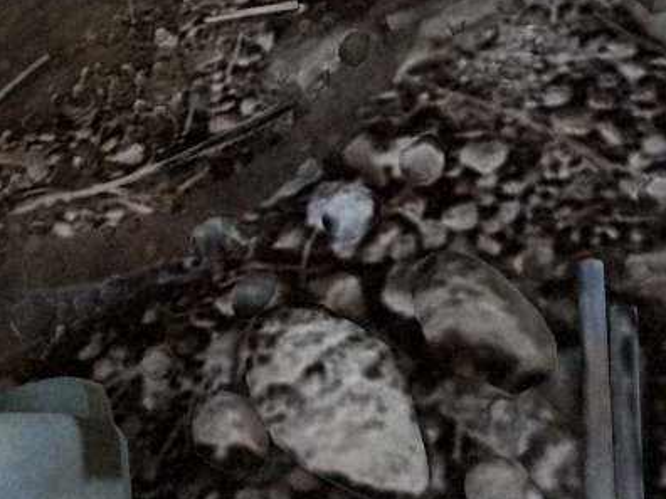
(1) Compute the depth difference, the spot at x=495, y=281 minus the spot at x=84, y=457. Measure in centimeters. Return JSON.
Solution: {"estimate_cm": 4.8}
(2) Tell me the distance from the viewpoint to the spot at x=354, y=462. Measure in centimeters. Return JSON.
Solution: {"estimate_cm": 17.7}
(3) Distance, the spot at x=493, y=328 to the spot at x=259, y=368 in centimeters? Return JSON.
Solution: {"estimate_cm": 6.3}
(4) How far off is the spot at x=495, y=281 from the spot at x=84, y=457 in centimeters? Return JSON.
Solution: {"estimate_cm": 10.9}
